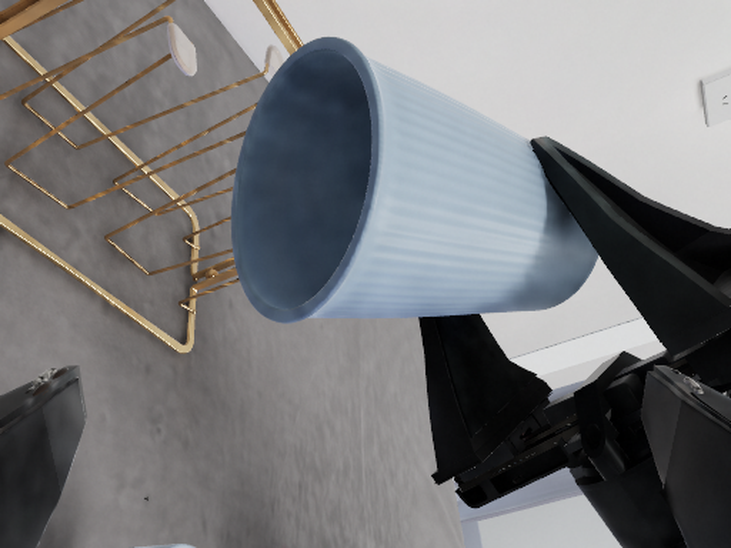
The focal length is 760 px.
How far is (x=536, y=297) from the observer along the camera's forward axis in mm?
256

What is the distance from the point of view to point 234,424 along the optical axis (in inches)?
22.12

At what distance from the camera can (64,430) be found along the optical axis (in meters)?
0.116

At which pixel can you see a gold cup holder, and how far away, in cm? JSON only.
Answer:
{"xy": [13, 14], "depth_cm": 38.8}

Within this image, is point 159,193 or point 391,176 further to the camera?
point 159,193

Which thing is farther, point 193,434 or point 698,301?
point 193,434

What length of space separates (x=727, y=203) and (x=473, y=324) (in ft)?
3.394

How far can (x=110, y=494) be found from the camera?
1.377 ft

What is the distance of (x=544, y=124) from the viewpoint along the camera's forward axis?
981 millimetres

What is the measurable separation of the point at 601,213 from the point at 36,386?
0.547ft

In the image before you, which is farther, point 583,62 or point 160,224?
point 583,62

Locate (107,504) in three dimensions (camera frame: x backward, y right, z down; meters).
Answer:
(-0.415, -0.142, 0.127)

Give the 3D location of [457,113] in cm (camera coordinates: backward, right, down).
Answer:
(-22.1, 2.7, -4.7)

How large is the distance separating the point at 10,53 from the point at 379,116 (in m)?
0.364

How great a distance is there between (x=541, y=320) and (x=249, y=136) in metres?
1.226

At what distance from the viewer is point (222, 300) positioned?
0.604m

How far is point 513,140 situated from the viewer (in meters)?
0.238

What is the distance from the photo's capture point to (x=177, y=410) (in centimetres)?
50.2
